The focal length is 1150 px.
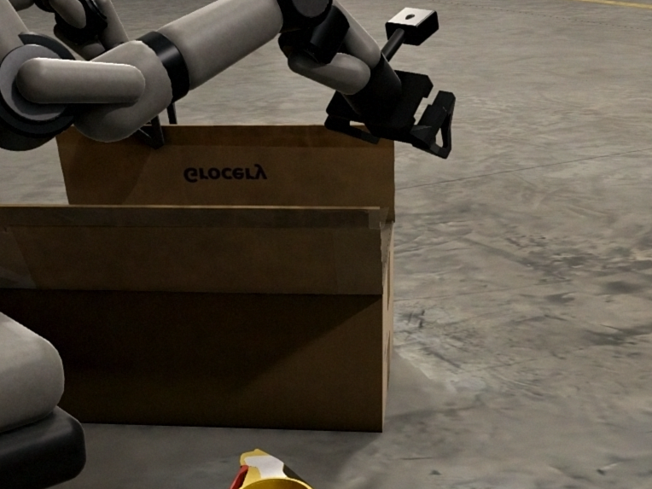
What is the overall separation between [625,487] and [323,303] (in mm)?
375

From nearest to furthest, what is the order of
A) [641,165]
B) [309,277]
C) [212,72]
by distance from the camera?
1. [212,72]
2. [309,277]
3. [641,165]

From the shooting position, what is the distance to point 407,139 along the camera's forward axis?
119.6 cm

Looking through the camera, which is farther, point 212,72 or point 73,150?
point 73,150

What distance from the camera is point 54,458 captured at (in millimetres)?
1092

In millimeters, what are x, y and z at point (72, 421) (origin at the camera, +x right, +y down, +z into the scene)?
(-248, 173, 1114)

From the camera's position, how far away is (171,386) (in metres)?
1.335

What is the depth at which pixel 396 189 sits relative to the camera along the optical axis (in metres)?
2.382

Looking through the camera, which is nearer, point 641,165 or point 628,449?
point 628,449

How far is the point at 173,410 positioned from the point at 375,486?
0.901 feet

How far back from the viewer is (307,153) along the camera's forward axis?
1503 mm

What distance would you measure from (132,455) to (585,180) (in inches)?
55.48

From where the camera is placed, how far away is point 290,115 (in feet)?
10.326

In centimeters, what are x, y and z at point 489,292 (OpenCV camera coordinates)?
(25.0, 7.4, 178.1)

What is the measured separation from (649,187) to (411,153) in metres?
0.568

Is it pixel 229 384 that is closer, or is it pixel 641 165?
pixel 229 384

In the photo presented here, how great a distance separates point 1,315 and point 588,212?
1331mm

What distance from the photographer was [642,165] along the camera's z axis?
252.5 centimetres

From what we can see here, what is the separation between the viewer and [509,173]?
2485 mm

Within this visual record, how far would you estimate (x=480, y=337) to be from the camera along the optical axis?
5.268 feet

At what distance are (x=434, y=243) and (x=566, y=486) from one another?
856mm

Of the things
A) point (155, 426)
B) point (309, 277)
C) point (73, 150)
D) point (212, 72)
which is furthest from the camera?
point (73, 150)

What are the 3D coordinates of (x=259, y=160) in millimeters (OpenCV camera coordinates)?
(-87, -110, 1515)
